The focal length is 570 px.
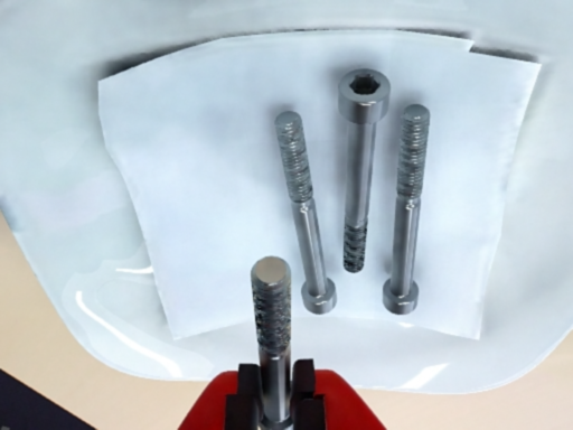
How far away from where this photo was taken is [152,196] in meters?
0.141

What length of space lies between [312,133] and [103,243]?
0.062 meters

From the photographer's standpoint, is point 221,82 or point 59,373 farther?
point 59,373

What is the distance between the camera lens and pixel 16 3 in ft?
0.279

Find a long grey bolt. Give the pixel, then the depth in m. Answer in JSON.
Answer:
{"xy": [364, 87], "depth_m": 0.112}

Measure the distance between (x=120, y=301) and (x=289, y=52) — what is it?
9.1 centimetres

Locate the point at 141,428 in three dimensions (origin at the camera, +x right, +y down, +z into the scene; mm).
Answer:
(-75, 110, 294)

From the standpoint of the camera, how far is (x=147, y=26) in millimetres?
96

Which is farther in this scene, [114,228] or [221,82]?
[114,228]

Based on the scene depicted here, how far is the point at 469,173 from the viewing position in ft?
0.450

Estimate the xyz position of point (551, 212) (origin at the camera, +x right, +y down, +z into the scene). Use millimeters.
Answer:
(64, -1, 137)

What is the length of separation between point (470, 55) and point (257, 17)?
3.9 centimetres

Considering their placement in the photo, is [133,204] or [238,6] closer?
[238,6]

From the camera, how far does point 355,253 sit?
0.151 meters

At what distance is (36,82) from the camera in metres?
0.101

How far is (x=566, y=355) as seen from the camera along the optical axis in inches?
8.69

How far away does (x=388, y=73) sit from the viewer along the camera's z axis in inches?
4.50

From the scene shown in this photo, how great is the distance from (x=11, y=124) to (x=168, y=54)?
0.111 feet
